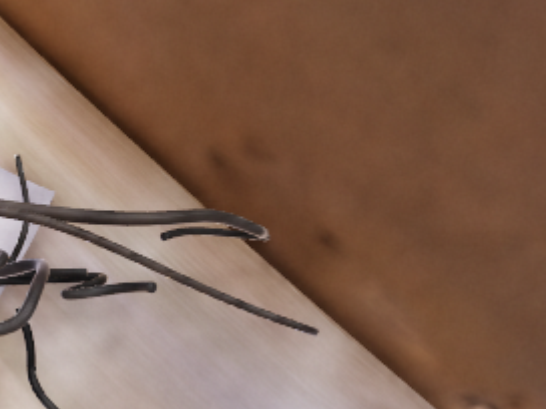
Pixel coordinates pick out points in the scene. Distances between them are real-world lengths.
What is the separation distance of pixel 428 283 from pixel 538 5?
0.474 feet

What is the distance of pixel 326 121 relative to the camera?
0.206 meters

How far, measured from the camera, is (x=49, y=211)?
13.8 centimetres

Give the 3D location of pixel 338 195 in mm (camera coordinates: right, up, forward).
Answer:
(32, 4, 230)

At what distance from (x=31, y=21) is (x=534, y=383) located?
0.396 metres

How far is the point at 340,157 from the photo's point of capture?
215 mm

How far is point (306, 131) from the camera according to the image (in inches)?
8.49

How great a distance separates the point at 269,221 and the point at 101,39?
0.478 feet

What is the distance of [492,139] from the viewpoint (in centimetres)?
16.9

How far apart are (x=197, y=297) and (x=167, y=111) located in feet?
0.348

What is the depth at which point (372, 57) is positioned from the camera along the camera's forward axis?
175mm

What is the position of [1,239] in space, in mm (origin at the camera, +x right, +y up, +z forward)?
(-129, -21, 201)

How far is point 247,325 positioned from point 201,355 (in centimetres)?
3.4

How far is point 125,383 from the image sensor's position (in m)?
0.203

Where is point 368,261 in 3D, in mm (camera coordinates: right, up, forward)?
(51, -31, 247)

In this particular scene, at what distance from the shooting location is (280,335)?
0.262m

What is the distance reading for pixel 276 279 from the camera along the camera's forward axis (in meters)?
0.283
